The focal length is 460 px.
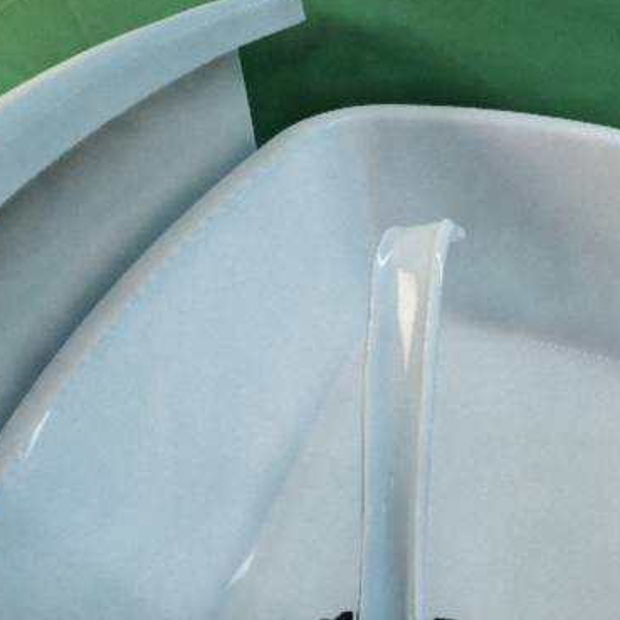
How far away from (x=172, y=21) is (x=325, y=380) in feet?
0.472

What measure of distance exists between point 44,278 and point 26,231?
14 millimetres

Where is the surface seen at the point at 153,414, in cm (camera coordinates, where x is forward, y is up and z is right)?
(12.1, -2.7, -4.4)

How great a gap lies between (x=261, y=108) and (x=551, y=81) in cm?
14.7

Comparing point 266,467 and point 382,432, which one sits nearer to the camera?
point 382,432

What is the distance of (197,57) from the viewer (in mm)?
112

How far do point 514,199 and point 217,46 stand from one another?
120 mm

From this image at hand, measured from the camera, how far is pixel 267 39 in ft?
0.682

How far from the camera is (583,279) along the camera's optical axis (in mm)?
164

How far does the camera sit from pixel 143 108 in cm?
12.8

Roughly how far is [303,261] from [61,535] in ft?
0.409

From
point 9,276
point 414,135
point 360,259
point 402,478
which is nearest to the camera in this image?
point 402,478

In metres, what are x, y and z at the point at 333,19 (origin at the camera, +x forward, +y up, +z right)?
(0.188, 0.136, 0.006)

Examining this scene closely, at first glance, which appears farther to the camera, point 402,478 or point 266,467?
point 266,467

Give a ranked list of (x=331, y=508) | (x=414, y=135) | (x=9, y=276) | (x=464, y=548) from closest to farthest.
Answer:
1. (x=9, y=276)
2. (x=464, y=548)
3. (x=331, y=508)
4. (x=414, y=135)

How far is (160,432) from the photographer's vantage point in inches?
4.82

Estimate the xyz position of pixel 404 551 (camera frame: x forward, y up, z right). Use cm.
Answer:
(7.3, -4.3, 1.6)

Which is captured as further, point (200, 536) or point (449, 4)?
point (449, 4)

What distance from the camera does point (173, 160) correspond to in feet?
0.476

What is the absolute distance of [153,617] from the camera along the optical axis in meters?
0.112

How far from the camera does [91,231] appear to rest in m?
0.121

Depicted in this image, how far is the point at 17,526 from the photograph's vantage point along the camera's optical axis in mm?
84

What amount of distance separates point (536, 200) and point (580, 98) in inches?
2.20
